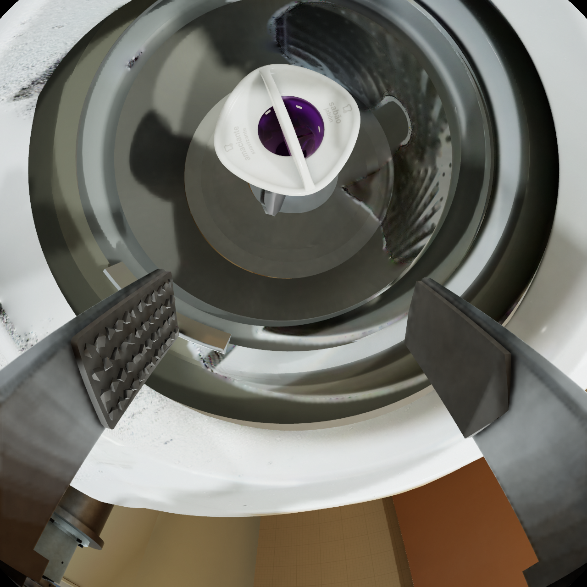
Please compare the white plastic container at pixel (308,136) and point (499,295) and say which is nearer to the camera. Reply in plain English.

It's point (499,295).

camera distance: point (418,530) less than point (347,18)? Answer yes or no.

no

How far away does point (391,469) sit from the point where this was shot (cm)? Reply in plain English.

18.2 cm from the camera.

Please verify whether the lens is less than 120 cm from point (214,269). Answer yes or no.

yes

Point (418,530) to the white plastic container at pixel (308,136), how far (cm)? Reply in plain English.

Somewhere around 197.1 cm.

How far into the scene is point (292,184), counting from the camera (cm)? Reply in plain English.

About 22.6 cm.

I'm checking: point (6,334) further than 30 cm from the camera? Answer yes or no.

no

